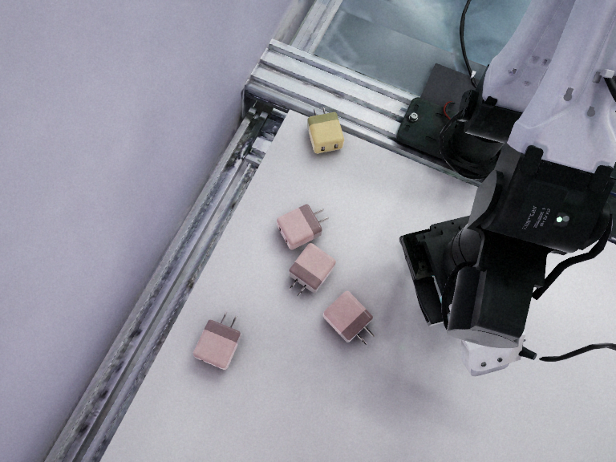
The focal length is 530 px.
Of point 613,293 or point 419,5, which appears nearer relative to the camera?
point 613,293

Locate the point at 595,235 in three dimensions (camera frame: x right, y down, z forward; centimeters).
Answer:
(20.9, 0.3, 38.2)

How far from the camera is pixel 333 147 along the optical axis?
0.700m

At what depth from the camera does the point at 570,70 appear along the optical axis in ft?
1.121

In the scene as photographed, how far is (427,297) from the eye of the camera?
551 millimetres

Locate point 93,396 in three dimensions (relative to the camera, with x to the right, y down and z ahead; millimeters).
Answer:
(-263, 203, 644)

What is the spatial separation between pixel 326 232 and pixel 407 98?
0.766ft

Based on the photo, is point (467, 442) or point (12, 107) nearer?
point (12, 107)

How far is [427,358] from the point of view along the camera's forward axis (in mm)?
624

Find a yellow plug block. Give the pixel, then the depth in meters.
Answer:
[322, 133], 0.690 meters

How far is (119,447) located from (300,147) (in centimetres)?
42.6

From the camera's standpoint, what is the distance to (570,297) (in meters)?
0.654

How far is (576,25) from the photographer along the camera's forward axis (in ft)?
1.139

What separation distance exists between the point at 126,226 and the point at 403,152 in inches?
14.73

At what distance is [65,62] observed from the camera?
0.373 meters

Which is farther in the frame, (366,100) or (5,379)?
(366,100)

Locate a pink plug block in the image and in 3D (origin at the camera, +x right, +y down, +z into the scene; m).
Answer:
[212,341], at (-0.108, 0.125, 0.597)

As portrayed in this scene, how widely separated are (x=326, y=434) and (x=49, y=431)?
31.7cm

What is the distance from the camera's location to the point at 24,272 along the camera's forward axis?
430 mm
